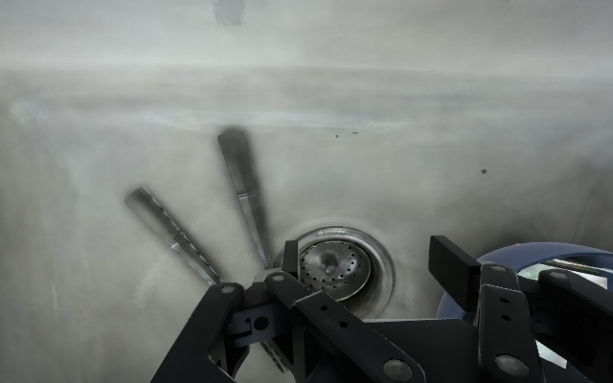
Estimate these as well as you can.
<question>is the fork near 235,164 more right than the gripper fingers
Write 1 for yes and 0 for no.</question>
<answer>0</answer>
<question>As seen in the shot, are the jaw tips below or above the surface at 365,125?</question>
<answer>below</answer>
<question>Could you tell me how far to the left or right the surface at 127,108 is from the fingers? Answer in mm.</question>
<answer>163 mm left</answer>
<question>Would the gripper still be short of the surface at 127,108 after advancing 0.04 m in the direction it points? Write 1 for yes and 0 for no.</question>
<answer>1</answer>
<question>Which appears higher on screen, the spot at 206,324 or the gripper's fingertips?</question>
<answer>the gripper's fingertips</answer>
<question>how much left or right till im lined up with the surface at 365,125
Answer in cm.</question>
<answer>1.8 cm right</answer>
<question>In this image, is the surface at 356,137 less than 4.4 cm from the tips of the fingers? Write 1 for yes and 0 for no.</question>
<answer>0</answer>
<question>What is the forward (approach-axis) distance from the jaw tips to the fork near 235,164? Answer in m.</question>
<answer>0.075 m</answer>
